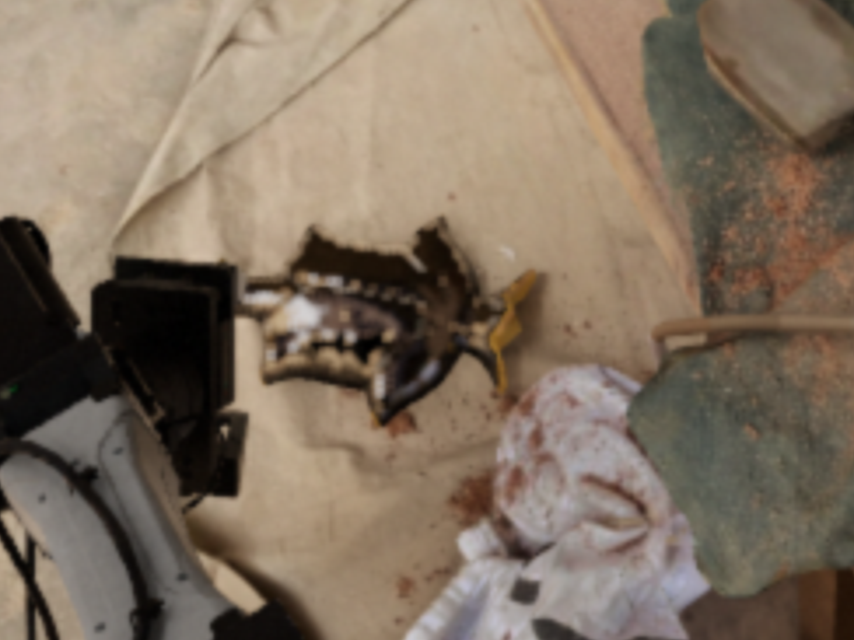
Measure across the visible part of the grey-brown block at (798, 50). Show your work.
Real span ≈ 5.9 cm
Opposite edges: (742, 107), (835, 14)
Span in the image = √((835 - 742)² + (107 - 14)²) = 132 px
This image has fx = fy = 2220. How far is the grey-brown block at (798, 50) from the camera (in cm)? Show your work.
Depth = focal length × real span / span in the image = 2220 × 5.9 / 132 = 99.2 cm
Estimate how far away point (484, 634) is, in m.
1.16
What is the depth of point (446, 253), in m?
1.33
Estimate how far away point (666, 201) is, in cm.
106.2
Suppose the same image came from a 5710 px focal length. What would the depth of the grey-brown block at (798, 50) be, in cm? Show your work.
Depth = focal length × real span / span in the image = 5710 × 5.9 / 132 = 255.2 cm
